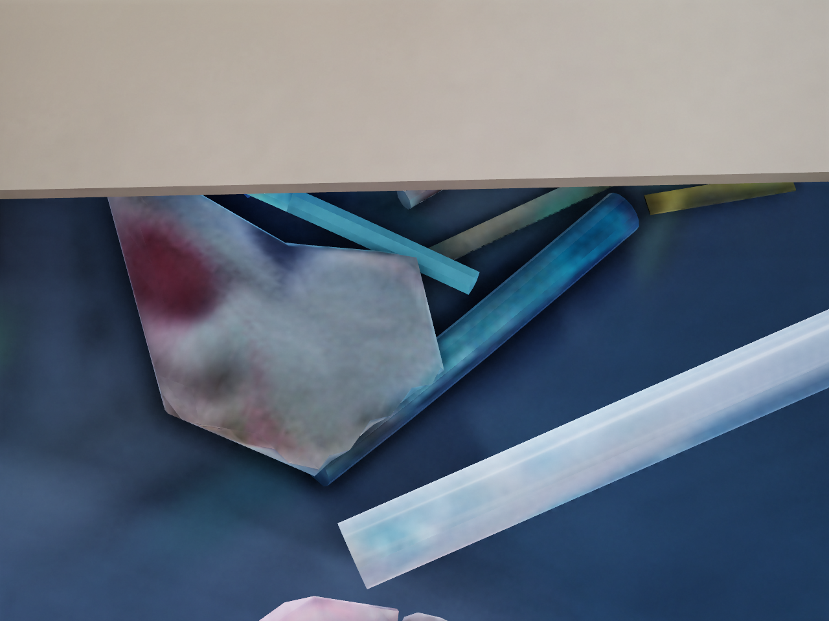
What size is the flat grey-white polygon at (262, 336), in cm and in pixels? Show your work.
Real span ~ 5.7 cm
Opposite edges: (134, 299), (428, 385)
Span in pixels = sqrt((428 - 134)**2 + (385 - 299)**2) = 306 px
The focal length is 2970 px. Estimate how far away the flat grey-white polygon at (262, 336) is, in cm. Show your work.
Depth = focal length * real span / span in pixels = 2970 * 5.7 / 306 = 55.3 cm
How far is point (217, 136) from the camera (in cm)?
52.5
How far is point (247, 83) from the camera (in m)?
0.531
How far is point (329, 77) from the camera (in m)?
0.528
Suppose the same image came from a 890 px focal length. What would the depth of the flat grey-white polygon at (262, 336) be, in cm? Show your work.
Depth = focal length * real span / span in pixels = 890 * 5.7 / 306 = 16.6 cm
